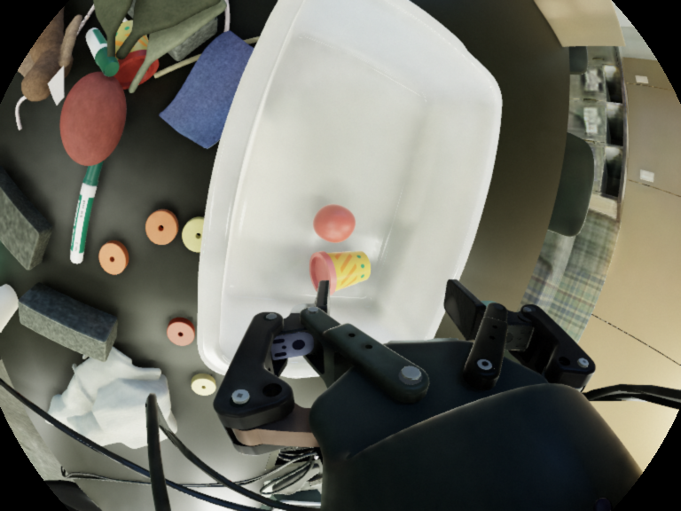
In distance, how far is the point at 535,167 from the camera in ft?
1.589

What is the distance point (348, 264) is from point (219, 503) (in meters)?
0.244

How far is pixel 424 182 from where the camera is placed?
0.983ft

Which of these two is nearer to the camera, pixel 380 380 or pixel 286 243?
pixel 380 380

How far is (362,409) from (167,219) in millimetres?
241

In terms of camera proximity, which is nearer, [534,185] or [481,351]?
[481,351]

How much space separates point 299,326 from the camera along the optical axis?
0.111 meters

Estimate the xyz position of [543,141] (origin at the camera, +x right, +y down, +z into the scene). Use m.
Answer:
(0.531, -0.299, 0.478)

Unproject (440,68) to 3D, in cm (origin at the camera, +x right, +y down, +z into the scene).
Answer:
(11.3, -21.2, 22.2)

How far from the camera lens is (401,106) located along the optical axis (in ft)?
0.936

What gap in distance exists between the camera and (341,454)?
47 mm

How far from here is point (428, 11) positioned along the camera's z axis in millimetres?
250

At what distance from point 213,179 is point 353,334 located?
12.5cm

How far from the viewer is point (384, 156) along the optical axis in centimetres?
29.9

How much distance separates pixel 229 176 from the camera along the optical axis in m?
0.145

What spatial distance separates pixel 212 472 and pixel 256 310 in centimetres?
18.4

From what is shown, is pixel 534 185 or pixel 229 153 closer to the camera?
pixel 229 153
